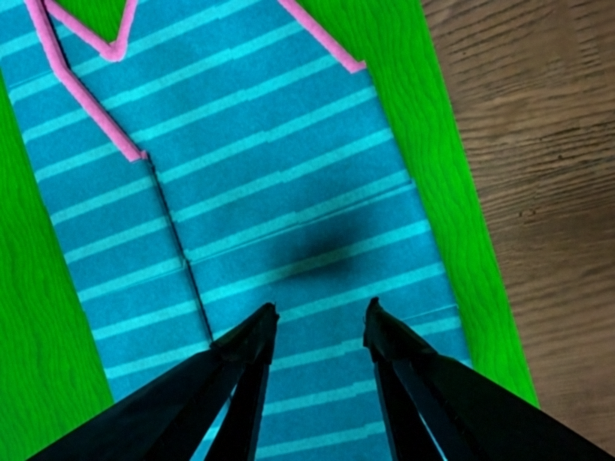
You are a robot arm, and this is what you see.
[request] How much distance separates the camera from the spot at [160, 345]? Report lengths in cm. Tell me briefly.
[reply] Depth: 13.7 centimeters.
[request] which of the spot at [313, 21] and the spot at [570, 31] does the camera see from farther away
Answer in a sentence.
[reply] The spot at [570, 31] is further.
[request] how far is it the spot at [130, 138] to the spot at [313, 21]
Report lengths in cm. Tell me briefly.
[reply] About 13.2 centimeters.
